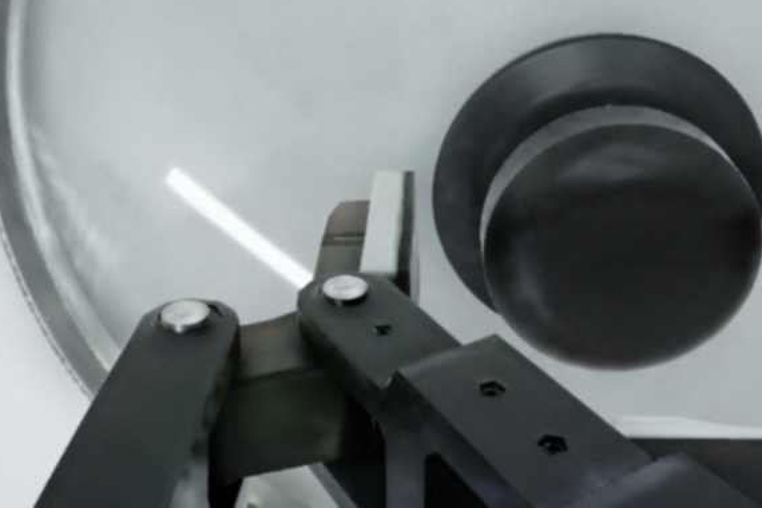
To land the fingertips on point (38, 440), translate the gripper 129 millimetres to the left, 84 millimetres down and 37 millimetres forward.
